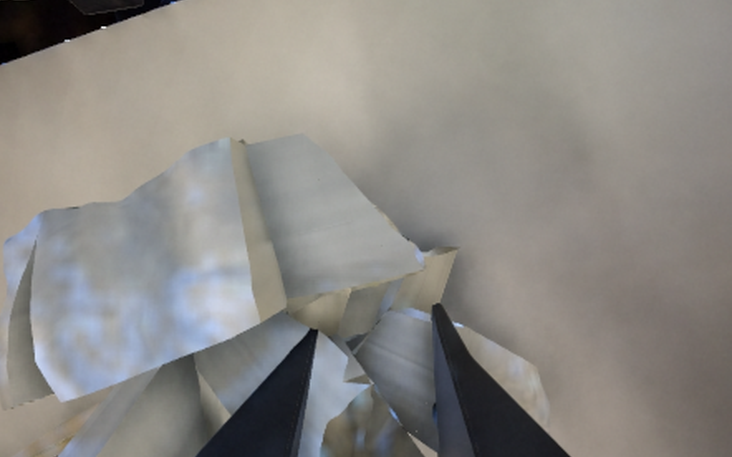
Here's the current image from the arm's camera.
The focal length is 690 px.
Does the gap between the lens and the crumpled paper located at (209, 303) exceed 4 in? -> Yes
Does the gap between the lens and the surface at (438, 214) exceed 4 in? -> Yes
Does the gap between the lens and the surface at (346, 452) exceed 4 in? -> Yes
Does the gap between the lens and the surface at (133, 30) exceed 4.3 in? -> Yes
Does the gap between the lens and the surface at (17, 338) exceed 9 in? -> No
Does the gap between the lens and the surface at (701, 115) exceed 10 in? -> No
